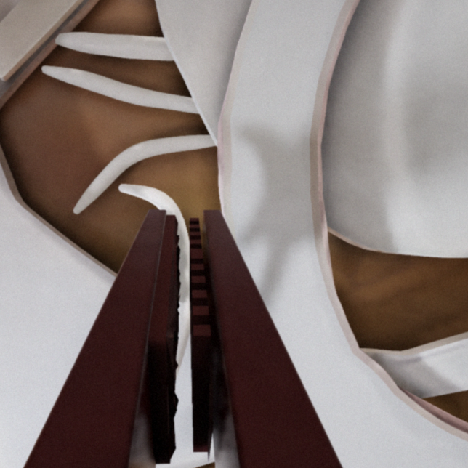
1. pointing at the white strip located at 115,45: required horizontal and vertical move
The move is 2.1 cm left and 4.7 cm up.
2. Tell me the distance from the camera to the white strip located at 115,45.
Roughly 11.2 cm from the viewpoint.
